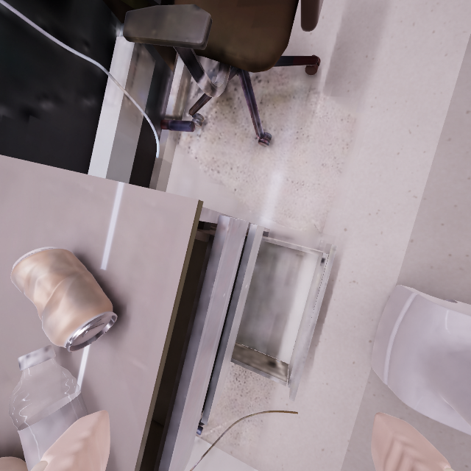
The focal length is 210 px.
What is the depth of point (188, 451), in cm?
48.6
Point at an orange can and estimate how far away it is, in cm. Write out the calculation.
Pixel: (65, 283)
Opposite edges: (33, 250), (93, 341)
Span in pixels = sqrt((93 - 33)^2 + (341 - 250)^2) = 109 px
Real span: about 13.0 cm
Depth = focal length * real span / span in pixels = 210 * 13.0 / 109 = 25.0 cm
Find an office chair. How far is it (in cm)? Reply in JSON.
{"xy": [262, 32], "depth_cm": 61.5}
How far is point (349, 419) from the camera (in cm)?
98.1
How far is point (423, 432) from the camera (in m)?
0.903
